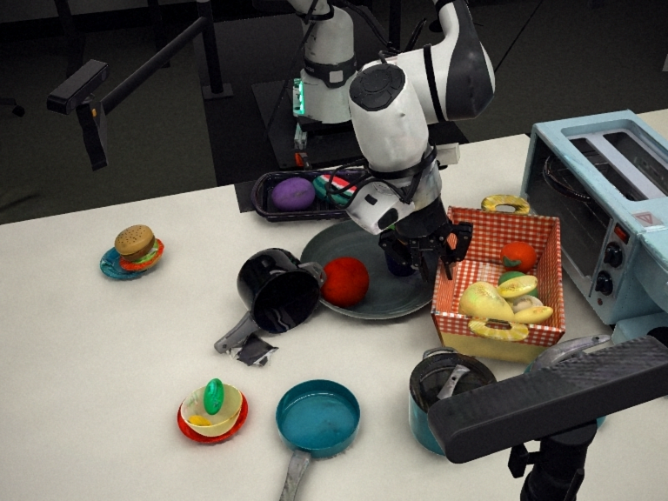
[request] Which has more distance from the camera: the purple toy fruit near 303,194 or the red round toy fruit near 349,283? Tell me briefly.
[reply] My answer is the purple toy fruit.
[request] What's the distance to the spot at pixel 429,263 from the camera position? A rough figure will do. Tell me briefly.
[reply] I'd say 44 inches.
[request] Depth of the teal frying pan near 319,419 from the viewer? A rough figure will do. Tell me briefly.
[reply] Around 35 inches.
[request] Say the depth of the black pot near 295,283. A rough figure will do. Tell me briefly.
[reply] 42 inches or so.
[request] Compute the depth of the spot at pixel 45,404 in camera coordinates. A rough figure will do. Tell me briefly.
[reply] Depth: 36 inches.
